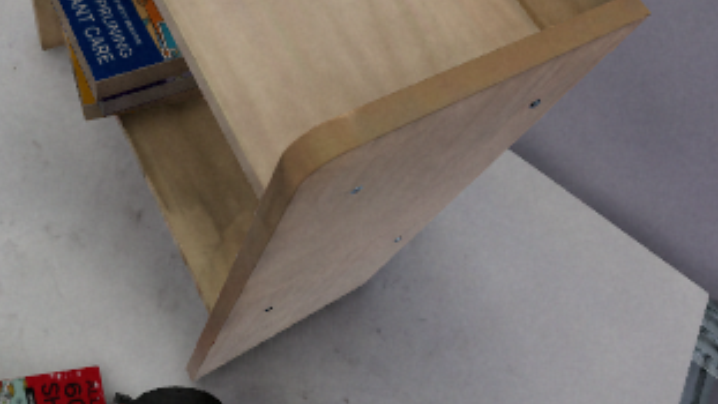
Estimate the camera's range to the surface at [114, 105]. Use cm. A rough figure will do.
49
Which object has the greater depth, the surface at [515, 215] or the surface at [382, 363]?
surface at [515, 215]
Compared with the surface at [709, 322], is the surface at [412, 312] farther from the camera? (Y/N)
N
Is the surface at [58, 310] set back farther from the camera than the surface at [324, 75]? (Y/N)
Y
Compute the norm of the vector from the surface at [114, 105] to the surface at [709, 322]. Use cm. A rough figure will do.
75
